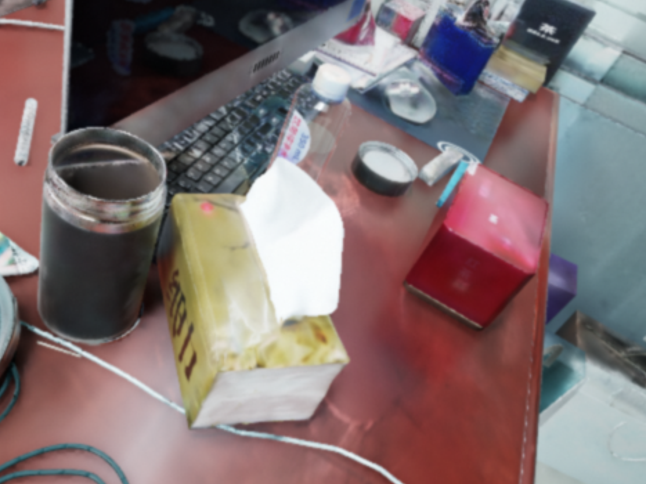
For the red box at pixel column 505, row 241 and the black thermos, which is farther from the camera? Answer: the red box
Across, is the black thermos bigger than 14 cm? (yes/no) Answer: no
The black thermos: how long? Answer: 16.8 cm
